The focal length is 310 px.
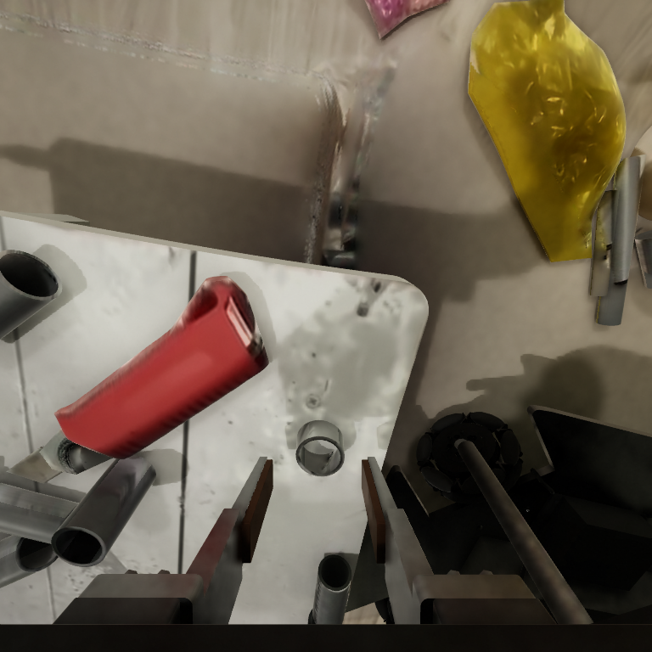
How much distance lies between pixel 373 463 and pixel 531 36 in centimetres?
46.1

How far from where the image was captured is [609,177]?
0.366 m

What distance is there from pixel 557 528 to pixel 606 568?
0.066m

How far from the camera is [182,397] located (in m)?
0.147

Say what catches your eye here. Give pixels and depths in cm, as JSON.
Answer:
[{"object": "grey pipe ring", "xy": [310, 463], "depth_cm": 16.7}, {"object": "grey pipes", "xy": [606, 276], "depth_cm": 41.4}, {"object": "red curved handle", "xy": [198, 370], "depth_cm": 14.3}, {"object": "yellow plastic bag", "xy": [531, 95], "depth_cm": 32.5}]

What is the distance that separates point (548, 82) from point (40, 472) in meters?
0.540

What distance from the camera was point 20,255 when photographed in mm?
136

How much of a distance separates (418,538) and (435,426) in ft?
0.496

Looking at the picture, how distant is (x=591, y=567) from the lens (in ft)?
1.190

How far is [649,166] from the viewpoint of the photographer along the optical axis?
1.196 feet

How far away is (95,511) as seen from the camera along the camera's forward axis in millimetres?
144

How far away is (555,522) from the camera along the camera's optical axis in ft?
1.237

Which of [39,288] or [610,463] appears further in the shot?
[610,463]

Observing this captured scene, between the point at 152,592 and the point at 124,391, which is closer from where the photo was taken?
the point at 152,592

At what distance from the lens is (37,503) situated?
177mm

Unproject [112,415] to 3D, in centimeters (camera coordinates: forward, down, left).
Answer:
(15.1, 4.4, 10.5)

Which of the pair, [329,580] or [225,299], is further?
[329,580]

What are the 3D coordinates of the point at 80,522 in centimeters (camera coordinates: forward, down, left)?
(13.8, 8.9, 11.1)
